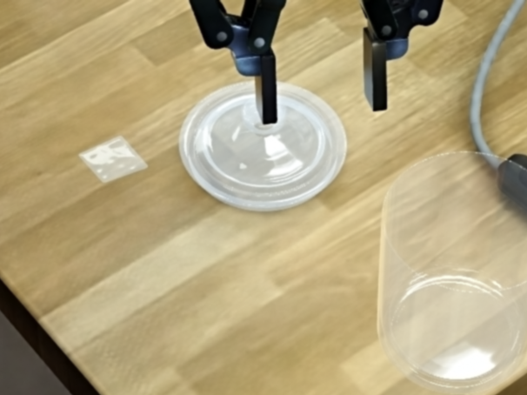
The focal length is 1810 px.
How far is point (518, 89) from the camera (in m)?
1.059
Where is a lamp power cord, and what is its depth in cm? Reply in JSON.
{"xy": [480, 85], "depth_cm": 103.6}
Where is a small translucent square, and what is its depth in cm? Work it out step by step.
Pixel: (119, 164)
Opposite edges: (91, 170), (134, 151)
Span in the image = √((134 - 91)² + (170 - 151)²) = 47 px
True span ≈ 2.7 cm
Distance from the camera = focal length × true span / span in the image = 1810 × 2.7 / 47 = 104.0 cm
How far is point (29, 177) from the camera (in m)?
1.002
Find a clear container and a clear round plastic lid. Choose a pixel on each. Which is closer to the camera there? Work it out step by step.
Clear container: at (453, 331), depth ≈ 87.5 cm
Clear round plastic lid: at (216, 149), depth ≈ 99.8 cm
Compare the depths: 87.5 < 99.8
Closer: clear container
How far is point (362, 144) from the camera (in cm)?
102.7
